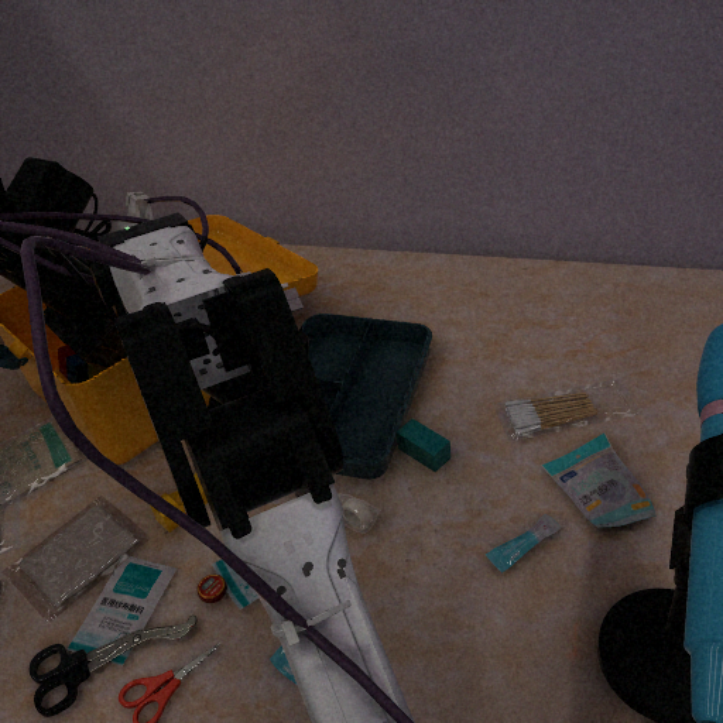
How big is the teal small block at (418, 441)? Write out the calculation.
Actual size: about 5.7 cm
Endpoints: (399, 429), (447, 460)
Size in pixels = sqrt((447 - 399)^2 + (460 - 429)^2) = 57 px
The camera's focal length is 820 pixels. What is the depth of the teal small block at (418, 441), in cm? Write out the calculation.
Distance = focal length * actual size / size in pixels = 820 * 5.7 / 57 = 82.0 cm
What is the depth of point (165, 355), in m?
0.435
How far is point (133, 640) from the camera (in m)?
0.709
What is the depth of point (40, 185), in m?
0.790
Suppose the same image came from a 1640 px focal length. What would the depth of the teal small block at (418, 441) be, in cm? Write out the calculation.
Distance = focal length * actual size / size in pixels = 1640 * 5.7 / 57 = 164.0 cm
